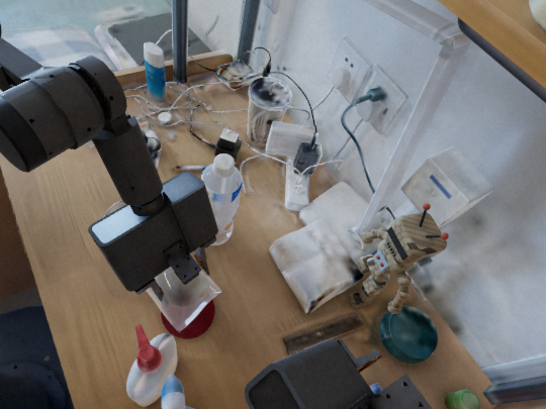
Q: What depth does the camera see the dark flat bar at column 346, row 325 at? Reply in plain English.
A: 61.5cm.
Q: Say whether the point at column 109, row 220 is located less than 20cm from the camera that shot this. (yes/no)
A: No.
Q: The point at column 48, row 346 is it farther from camera than the point at column 413, row 232? (yes/no)
A: Yes.
Q: What's the z-distance of the point at column 374, row 222 from the camera? Reply in plain English.
A: It's about 66.6cm away.
Q: The point at column 18, row 353 or the point at column 147, row 222: which one is nearer the camera? Reply in plain English.
A: The point at column 147, row 222 is closest.
